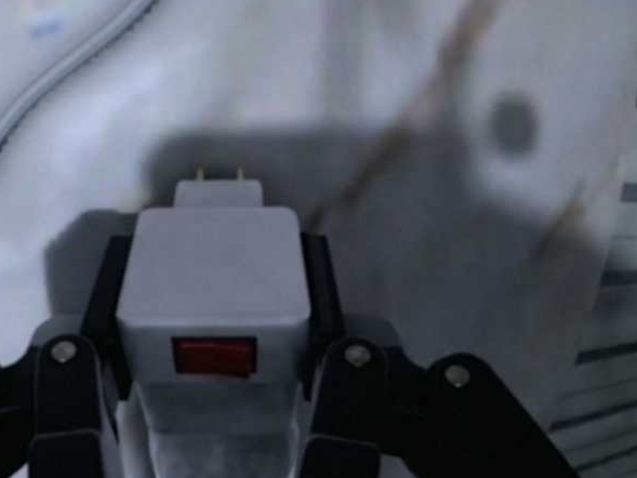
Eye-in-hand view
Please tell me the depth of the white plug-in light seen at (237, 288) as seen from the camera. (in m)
Depth: 0.110 m.
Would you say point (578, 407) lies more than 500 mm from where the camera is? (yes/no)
No.
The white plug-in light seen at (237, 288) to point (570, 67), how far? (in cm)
Roughly 17.0 cm in a straight line.
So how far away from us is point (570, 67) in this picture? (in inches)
Somewhere near 7.7 in.
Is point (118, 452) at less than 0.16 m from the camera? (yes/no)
Yes.
